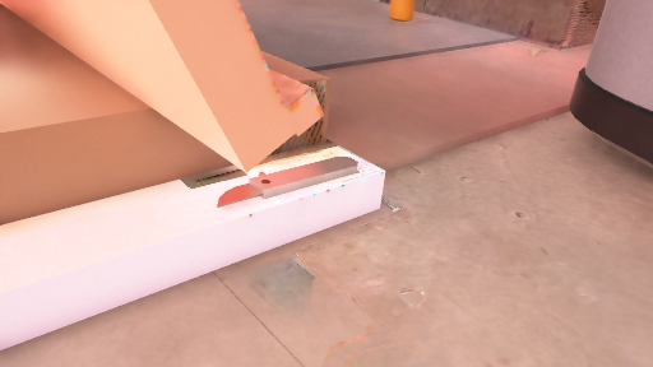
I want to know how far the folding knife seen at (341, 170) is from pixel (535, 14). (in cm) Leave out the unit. 90.2
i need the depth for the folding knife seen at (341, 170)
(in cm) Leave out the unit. 45.8
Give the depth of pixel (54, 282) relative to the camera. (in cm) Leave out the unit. 31.7
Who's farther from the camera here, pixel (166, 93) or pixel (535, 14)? pixel (535, 14)
